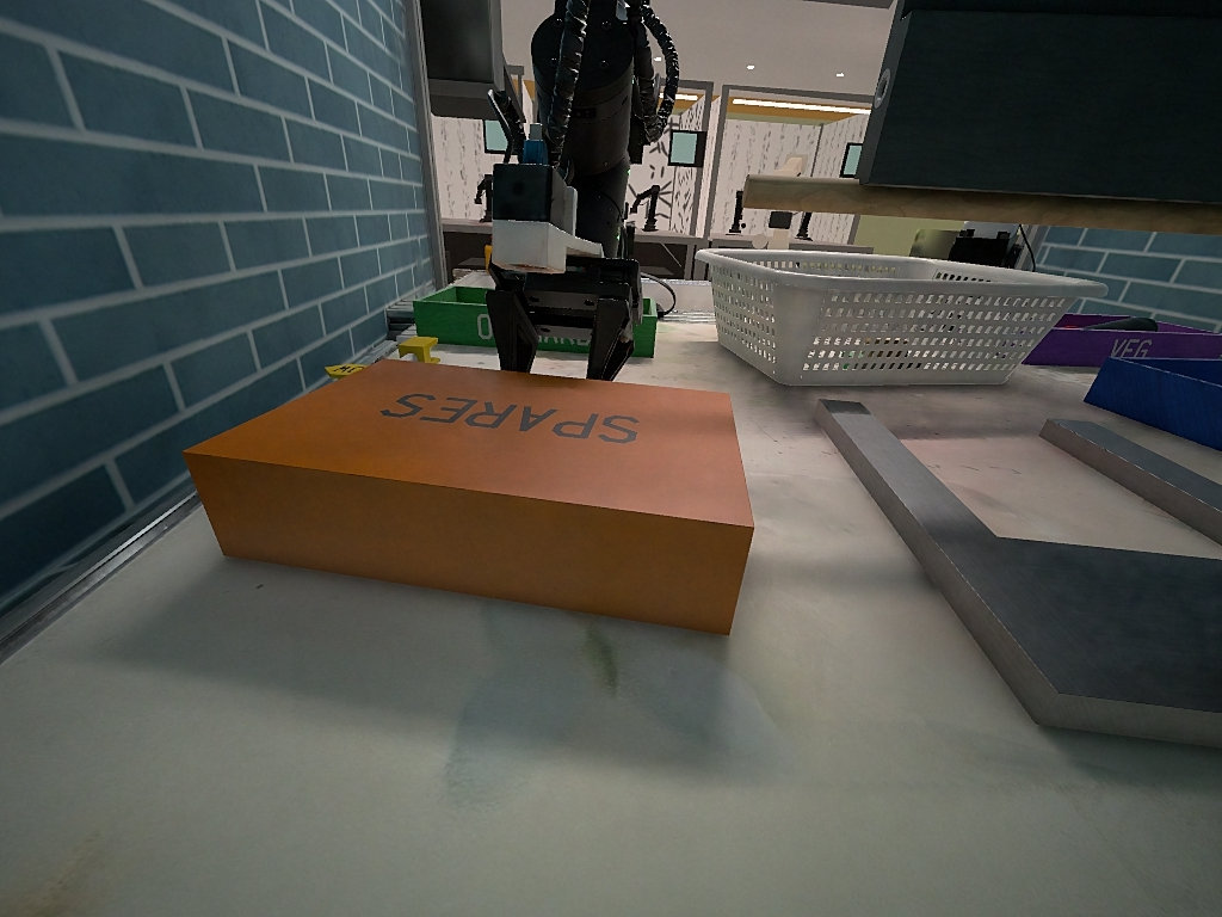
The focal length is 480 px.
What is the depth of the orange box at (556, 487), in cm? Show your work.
Physical size ≈ 22.1 cm
Opposite edges: (221, 434), (752, 518)
Size in pixels = √((752 − 221)² + (518 − 434)²) = 538 px
Distance from the camera = focal length × physical size / size in pixels = 480 × 22.1 / 538 = 19.7 cm
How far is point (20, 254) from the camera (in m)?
0.231
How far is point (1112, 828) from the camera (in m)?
0.133
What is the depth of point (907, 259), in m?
0.655
